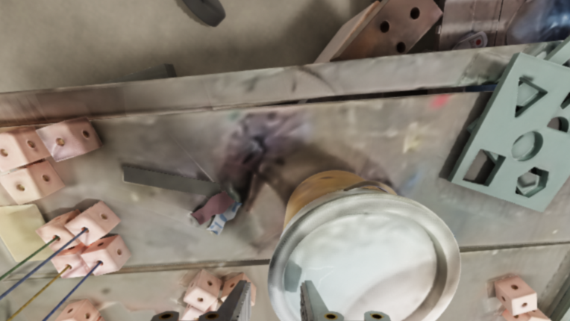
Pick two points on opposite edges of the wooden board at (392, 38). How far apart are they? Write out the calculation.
Real span: about 9.8 cm
Opposite edges: (369, 15), (407, 52)
Apparent span = sqrt((407 - 369)^2 + (52 - 15)^2) = 53 px
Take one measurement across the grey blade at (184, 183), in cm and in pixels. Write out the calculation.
Real span: about 9.8 cm
Opposite edges: (124, 173), (219, 190)
Apparent span = sqrt((219 - 124)^2 + (190 - 173)^2) = 97 px
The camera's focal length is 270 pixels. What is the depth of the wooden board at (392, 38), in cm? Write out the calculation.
Depth = focal length * real span / apparent span = 270 * 9.8 / 53 = 49.9 cm
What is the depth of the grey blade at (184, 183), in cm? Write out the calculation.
Depth = focal length * real span / apparent span = 270 * 9.8 / 97 = 27.3 cm
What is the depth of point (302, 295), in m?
0.160
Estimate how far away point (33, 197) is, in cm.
25.5
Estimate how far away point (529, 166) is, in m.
0.269
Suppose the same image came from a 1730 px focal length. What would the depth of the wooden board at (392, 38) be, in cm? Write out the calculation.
Depth = focal length * real span / apparent span = 1730 * 9.8 / 53 = 319.9 cm
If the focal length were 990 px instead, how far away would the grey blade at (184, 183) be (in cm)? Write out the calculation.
Depth = focal length * real span / apparent span = 990 * 9.8 / 97 = 100.0 cm
